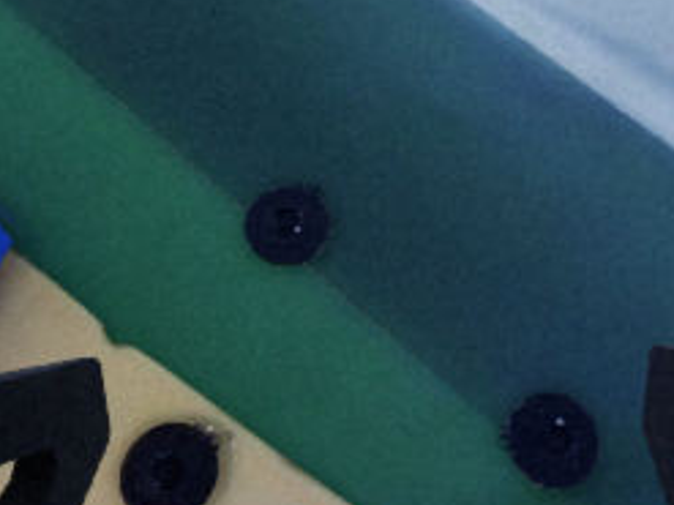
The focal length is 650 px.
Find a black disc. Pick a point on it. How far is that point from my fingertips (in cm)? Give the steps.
Where the fingertips would meet: at (372, 392), depth ≈ 9.9 cm
Black disc: at (186, 462), depth ≈ 35.0 cm
Ahead = object depth - fingertip depth = 35.0 - 9.9 = 25.1 cm
Right of the fingertips ≈ -11.6 cm
Down from the fingertips ≈ 10.5 cm
Total distance = sqrt(ahead^2 + right^2 + down^2) = sqrt(25.1^2 + (-11.6)^2 + 10.5^2) = 29.6 cm
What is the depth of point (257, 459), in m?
0.363
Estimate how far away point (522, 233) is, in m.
0.442
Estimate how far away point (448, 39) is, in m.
0.504
